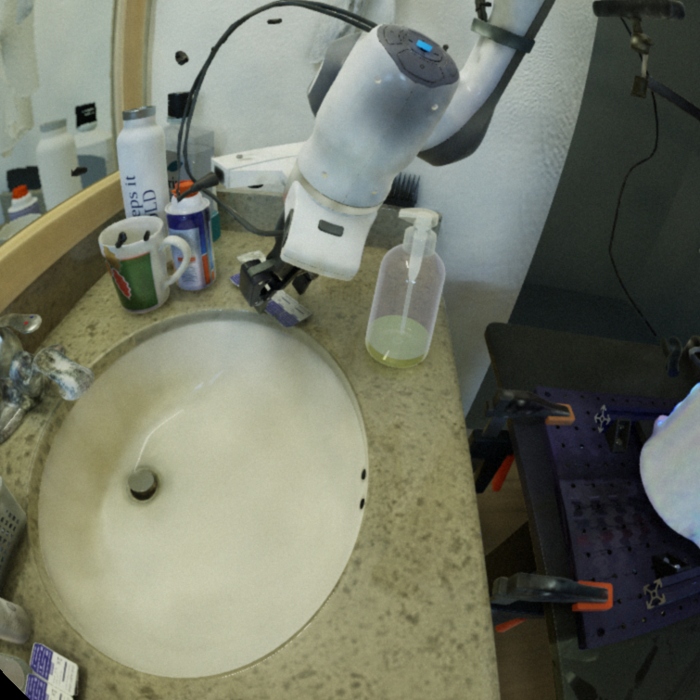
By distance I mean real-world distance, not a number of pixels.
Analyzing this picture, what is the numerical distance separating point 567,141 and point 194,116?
655mm

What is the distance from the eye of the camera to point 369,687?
186 mm

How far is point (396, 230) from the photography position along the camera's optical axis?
616 millimetres

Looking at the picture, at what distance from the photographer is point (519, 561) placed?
36.5 centimetres

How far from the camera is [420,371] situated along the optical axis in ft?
1.392

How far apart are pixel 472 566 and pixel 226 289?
45.6 cm

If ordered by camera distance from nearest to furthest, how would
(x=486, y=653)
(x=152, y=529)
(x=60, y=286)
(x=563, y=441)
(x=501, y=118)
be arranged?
1. (x=486, y=653)
2. (x=563, y=441)
3. (x=152, y=529)
4. (x=60, y=286)
5. (x=501, y=118)

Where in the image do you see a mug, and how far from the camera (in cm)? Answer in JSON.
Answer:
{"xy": [129, 267], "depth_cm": 39.9}

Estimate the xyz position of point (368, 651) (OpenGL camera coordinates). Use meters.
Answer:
(0.004, -0.220, -0.207)

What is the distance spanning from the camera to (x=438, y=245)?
64.3 cm

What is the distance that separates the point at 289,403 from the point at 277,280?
0.565 ft

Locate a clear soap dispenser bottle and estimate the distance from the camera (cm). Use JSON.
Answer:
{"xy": [398, 326], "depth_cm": 38.5}

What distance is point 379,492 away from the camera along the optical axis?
1.016 ft

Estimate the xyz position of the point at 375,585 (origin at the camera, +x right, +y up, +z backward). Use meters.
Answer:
(0.013, -0.183, -0.248)

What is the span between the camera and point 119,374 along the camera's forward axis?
424mm

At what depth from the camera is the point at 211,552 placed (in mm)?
375

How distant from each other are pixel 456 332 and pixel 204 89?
69.4 centimetres

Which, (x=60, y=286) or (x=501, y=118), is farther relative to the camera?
(x=501, y=118)

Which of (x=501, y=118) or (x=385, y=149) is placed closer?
(x=385, y=149)
